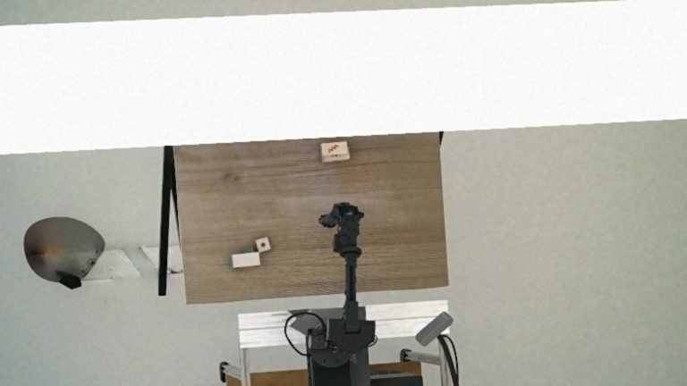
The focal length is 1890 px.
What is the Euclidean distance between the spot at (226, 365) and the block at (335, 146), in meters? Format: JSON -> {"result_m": 0.71}
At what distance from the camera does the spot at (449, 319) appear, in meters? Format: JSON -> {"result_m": 4.12}
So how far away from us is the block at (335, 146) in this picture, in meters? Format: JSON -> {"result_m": 4.41}
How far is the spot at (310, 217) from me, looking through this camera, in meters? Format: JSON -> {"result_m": 4.44}
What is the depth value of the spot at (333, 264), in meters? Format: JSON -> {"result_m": 4.45}
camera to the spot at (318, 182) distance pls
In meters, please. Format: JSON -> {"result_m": 4.45}
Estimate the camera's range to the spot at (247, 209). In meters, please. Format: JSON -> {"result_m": 4.42}
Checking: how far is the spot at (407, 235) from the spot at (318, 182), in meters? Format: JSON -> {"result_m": 0.25}
